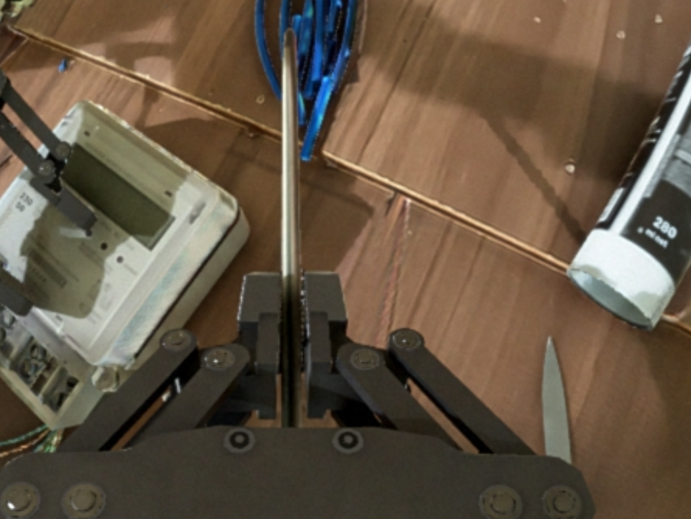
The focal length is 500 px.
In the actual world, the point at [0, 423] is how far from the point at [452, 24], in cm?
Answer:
32.6 cm
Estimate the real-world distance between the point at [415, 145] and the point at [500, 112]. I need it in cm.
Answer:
4.8 cm
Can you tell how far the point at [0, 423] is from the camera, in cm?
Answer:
21.6 cm
